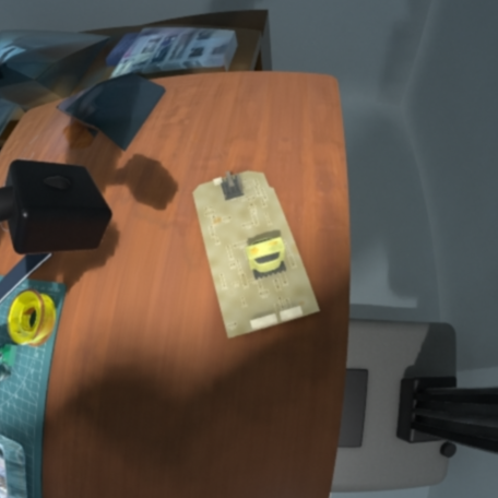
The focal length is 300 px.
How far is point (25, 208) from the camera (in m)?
0.083
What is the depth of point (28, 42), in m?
0.406
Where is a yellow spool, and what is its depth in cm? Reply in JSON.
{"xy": [42, 307], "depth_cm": 20.6}
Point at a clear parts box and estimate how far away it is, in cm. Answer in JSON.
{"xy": [13, 465], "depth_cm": 16.3}
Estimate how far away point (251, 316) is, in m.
0.206
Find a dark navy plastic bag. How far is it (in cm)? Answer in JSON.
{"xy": [119, 114], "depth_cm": 29.5}
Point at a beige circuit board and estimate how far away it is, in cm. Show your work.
Pixel: (273, 277)
Edge pixels: (208, 260), (292, 235)
Size in the image = √((292 − 208)² + (260 − 235)²) = 88 px
True size ≈ 6.6 cm
Depth = focal length × true size / size in the image = 300 × 6.6 / 88 = 22.5 cm
